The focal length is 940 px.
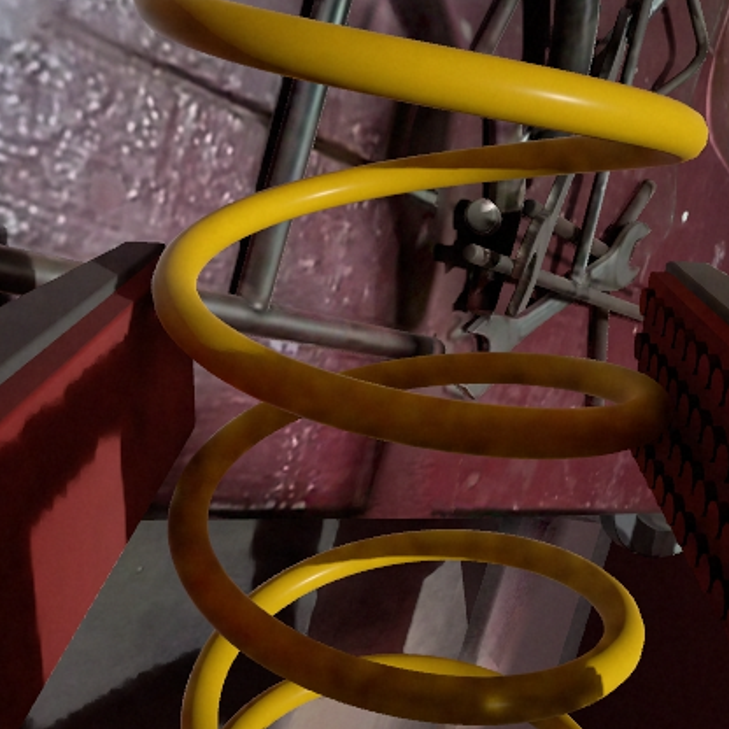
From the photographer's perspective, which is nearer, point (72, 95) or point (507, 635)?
point (72, 95)

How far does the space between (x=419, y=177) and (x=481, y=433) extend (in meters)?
0.049

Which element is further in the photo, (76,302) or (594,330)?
(594,330)

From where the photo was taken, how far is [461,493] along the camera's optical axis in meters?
0.386

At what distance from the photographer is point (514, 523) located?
1.342 meters

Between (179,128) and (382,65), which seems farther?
(179,128)

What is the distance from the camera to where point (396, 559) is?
0.424 feet

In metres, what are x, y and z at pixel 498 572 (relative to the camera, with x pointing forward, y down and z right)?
(1.345, 0.298, 0.193)

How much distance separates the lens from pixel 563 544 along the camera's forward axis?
146.0 centimetres

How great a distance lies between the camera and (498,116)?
0.065 m

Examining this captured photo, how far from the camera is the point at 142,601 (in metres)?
1.627

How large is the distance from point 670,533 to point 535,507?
0.553m

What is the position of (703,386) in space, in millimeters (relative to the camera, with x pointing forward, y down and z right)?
(81, 2, 29)

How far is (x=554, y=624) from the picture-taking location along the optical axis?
151.5cm

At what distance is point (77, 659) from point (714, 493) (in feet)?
5.347

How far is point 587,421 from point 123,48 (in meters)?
0.181

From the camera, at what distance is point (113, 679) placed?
1623mm
